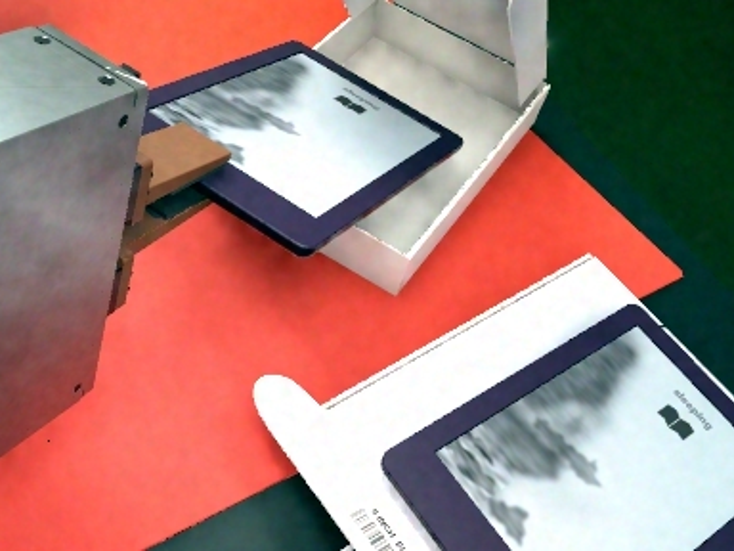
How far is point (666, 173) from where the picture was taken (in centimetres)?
57.7

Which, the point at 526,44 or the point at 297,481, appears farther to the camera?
the point at 526,44

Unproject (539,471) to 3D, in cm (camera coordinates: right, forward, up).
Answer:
(7.2, 38.6, -8.2)

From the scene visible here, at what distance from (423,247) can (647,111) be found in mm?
229

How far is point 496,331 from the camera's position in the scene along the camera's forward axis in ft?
1.431

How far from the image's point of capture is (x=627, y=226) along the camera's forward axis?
0.540 metres

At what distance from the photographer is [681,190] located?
57.0cm

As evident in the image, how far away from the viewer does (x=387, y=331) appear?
0.470m

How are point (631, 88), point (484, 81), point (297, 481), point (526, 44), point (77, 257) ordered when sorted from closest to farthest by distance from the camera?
point (77, 257) < point (297, 481) < point (526, 44) < point (484, 81) < point (631, 88)

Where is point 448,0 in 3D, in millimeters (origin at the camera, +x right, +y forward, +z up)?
(46, 527, 155)

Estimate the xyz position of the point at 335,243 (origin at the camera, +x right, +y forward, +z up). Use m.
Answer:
(-0.016, 0.483, 0.016)

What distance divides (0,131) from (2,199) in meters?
0.021

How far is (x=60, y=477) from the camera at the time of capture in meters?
0.400

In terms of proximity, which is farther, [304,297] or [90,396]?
[304,297]

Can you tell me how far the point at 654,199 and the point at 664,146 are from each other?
52mm

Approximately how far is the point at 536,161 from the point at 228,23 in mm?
215

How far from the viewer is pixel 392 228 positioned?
1.669ft

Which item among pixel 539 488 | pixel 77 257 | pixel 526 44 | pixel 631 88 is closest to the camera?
pixel 77 257

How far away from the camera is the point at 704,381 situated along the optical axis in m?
0.426

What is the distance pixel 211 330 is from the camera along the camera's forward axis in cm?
45.6

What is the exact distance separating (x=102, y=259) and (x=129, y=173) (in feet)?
0.116

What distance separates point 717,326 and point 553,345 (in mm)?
126

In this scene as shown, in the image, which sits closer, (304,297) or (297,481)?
(297,481)
